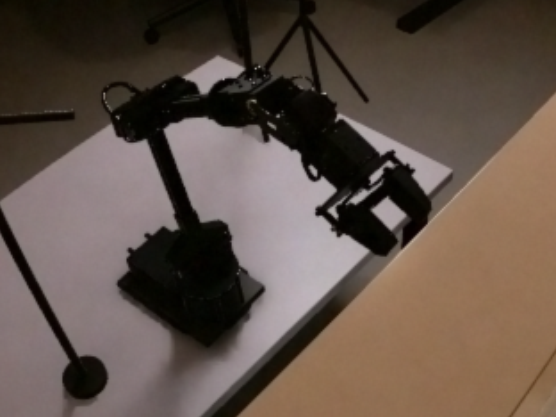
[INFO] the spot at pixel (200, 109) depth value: 728 mm
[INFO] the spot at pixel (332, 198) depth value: 561 mm
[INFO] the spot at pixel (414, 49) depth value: 2333 mm
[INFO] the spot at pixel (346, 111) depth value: 2105 mm
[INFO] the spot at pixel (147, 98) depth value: 837 mm
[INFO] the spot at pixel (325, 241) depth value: 1154 mm
